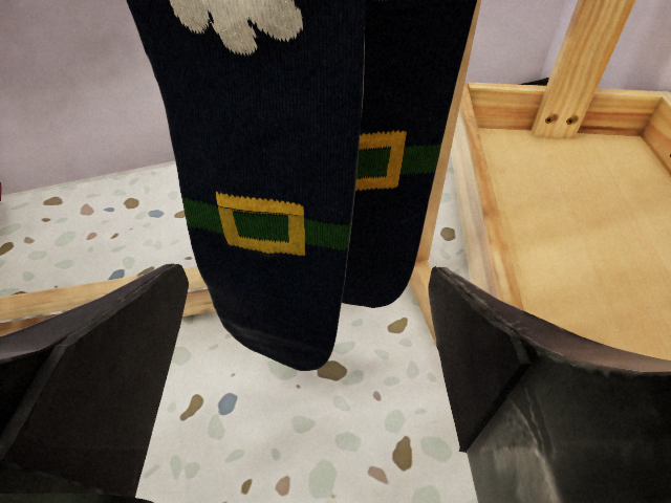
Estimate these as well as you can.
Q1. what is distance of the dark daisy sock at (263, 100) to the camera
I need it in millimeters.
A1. That's 136 millimetres.

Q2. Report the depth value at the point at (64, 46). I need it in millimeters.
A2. 400 millimetres or so.

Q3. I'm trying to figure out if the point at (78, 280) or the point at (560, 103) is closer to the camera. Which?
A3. Should be the point at (78, 280).

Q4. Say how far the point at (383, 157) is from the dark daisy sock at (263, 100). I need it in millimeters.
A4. Roughly 73 millimetres.

